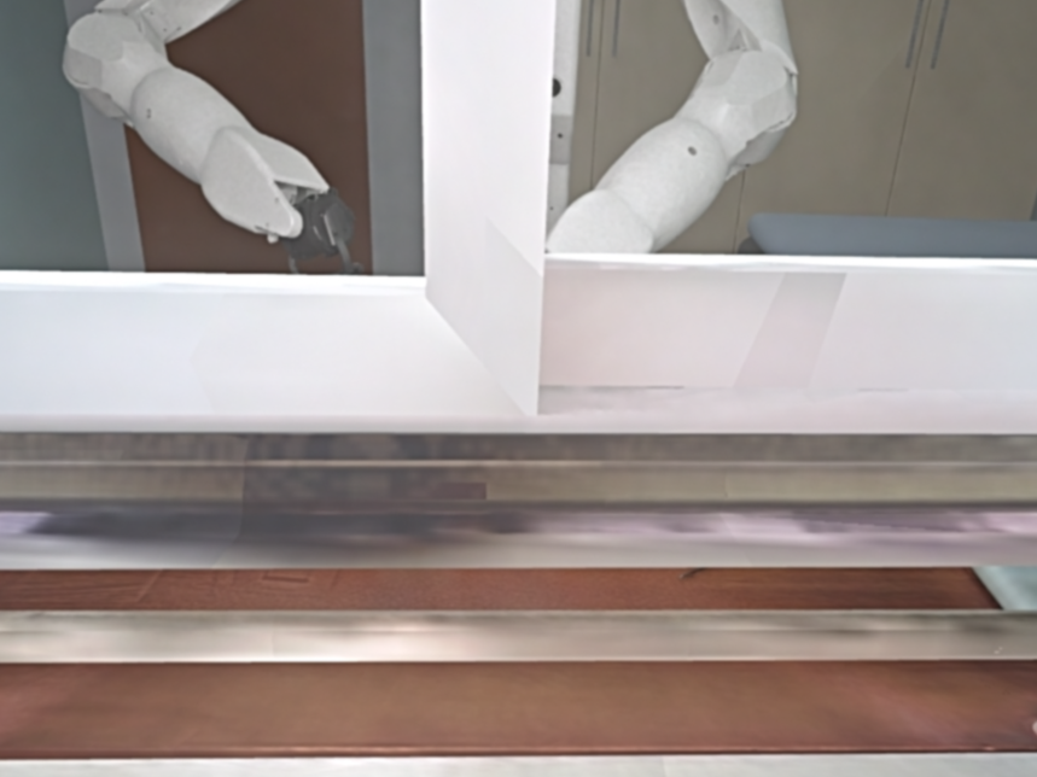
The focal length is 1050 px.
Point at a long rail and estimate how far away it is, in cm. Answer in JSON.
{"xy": [62, 646], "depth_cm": 71.9}
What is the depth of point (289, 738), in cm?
85.2
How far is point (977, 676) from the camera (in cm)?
96.0
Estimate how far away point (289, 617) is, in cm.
73.2
